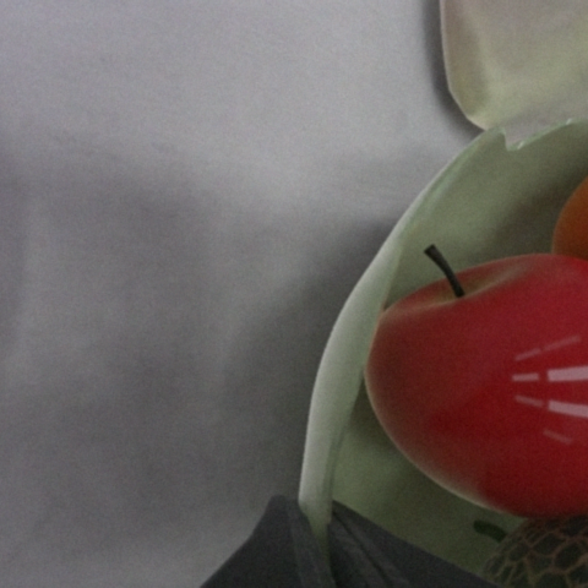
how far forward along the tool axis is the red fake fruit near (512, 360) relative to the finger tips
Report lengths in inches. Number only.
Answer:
0.2
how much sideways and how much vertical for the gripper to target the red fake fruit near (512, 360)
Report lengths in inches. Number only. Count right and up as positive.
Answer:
+1.8, +1.3
